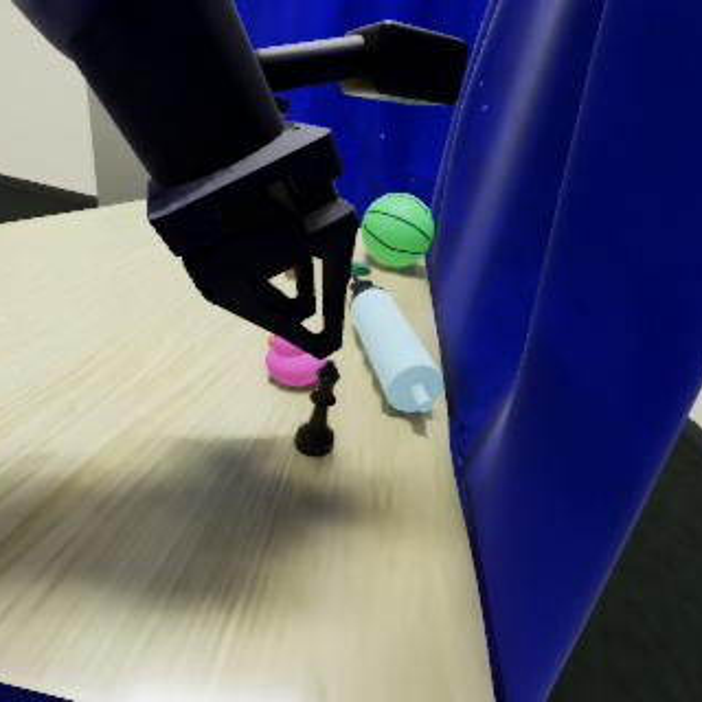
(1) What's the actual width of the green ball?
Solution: 13.0 centimeters
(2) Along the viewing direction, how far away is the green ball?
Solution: 65.0 centimeters
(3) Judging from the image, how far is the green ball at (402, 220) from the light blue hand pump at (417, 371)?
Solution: 42.8 centimeters
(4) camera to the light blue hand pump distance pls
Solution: 29.8 centimeters
